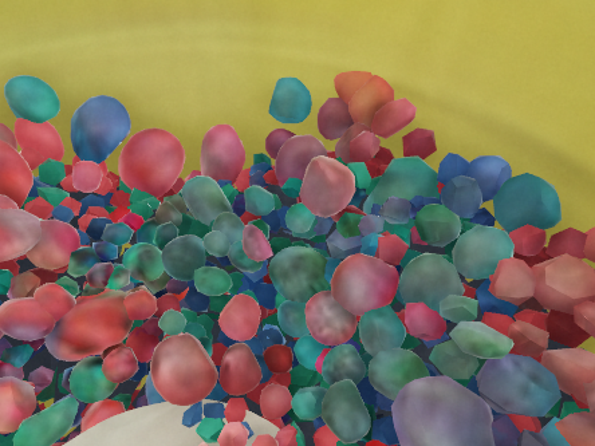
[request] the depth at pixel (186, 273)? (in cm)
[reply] approx. 7.2 centimetres
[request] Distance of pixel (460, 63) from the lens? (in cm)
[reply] approx. 7.4 centimetres
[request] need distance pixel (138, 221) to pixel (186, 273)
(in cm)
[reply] approx. 1.6 centimetres
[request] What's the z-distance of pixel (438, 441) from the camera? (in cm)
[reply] approx. 4.7 centimetres
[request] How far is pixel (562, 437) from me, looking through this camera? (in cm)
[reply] approx. 4.8 centimetres
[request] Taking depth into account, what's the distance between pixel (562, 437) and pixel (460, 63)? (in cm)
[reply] approx. 6.1 centimetres
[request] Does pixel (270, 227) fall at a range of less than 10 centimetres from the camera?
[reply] yes
